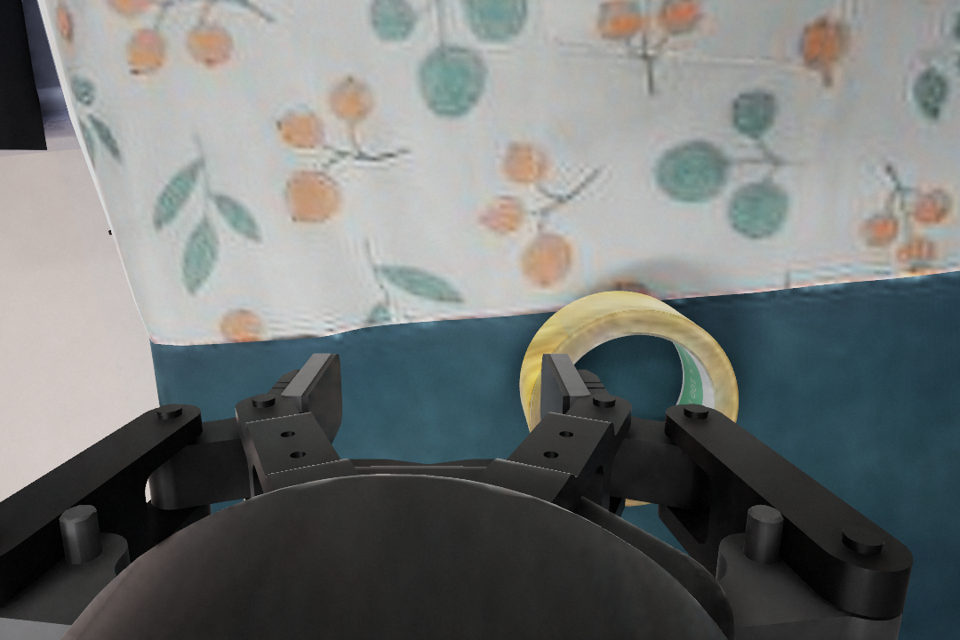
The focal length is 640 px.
### Give the vertical distance between the gripper's pointing direction and point (899, 231) in the hand-mounted camera view. [millimetres]
up: 28mm

### From the wrist cam's point of view, where is point (900, 275) relative to the gripper's aim, horizontally and vertically, in millimetres?
right: 235mm, then up: 5mm

### What offset, measured in the gripper's frame, separates the fingertips from point (822, 441), in millimetres?
right: 207mm, then down: 89mm, then forward: 157mm

### What's the lateral misalignment of point (899, 231) relative to the jaws, in millimetres?
right: 230mm

### How far forward until the jaws are level with point (899, 231), in millimetres?
156mm

